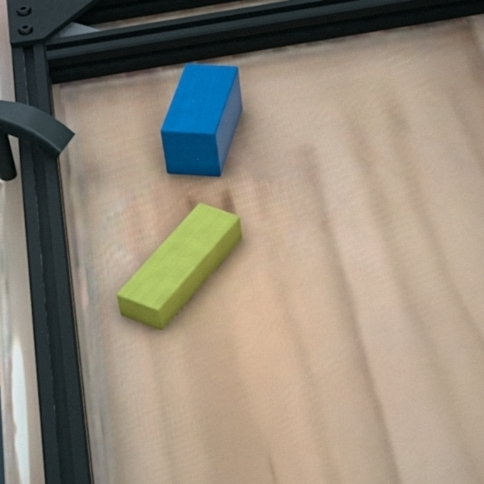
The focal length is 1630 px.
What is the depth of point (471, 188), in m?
0.847
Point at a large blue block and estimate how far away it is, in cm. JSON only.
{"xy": [213, 115], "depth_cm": 86.3}
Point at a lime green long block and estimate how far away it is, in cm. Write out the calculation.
Pixel: (174, 283)
Endpoints: (158, 247), (201, 284)
Span in the image = sqrt((201 - 158)^2 + (284 - 247)^2) = 57 px
Physical span ≈ 2.8 cm
Distance from the camera = focal length * physical span / span in the image = 1630 * 2.8 / 57 = 80.1 cm
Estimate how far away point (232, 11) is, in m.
0.953
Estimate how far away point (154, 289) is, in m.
0.789
